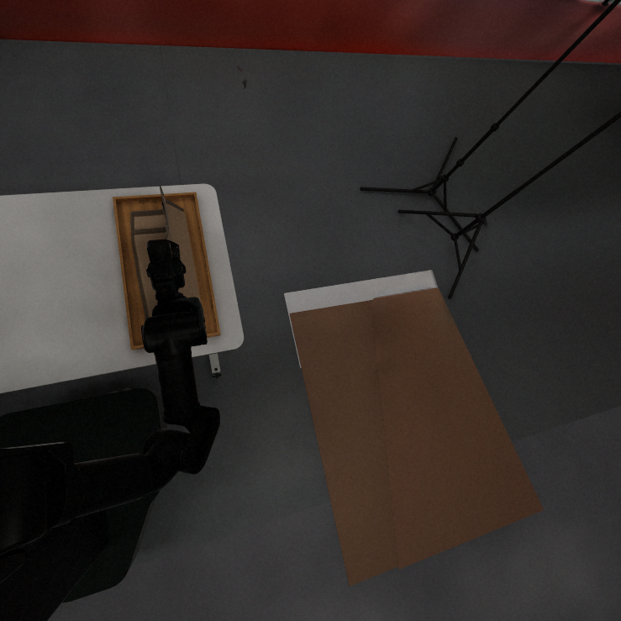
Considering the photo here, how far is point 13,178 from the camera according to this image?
189.6cm

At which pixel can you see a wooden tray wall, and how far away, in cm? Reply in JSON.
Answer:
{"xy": [115, 213], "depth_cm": 115.3}

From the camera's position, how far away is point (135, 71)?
223.6 cm

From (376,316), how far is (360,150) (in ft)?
3.833

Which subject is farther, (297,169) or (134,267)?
(297,169)

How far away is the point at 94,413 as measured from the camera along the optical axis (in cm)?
142.8

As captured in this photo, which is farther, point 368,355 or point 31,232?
point 368,355

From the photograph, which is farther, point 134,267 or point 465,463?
point 465,463

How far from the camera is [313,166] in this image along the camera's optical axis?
7.762 ft

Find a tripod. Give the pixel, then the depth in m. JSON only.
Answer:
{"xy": [613, 4], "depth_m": 1.359}

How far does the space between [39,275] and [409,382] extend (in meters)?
1.811

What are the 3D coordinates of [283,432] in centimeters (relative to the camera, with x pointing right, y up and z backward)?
(-14.0, -63.4, -188.6)

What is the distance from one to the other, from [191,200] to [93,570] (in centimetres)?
136.8

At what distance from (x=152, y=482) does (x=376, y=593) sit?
1.648m

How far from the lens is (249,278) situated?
206.2 cm

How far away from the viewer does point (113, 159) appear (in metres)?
2.054

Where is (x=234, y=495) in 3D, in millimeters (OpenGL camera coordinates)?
(-370, -895, -1754)

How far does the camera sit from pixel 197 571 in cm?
163.7

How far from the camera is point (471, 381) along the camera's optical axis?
2.221 meters
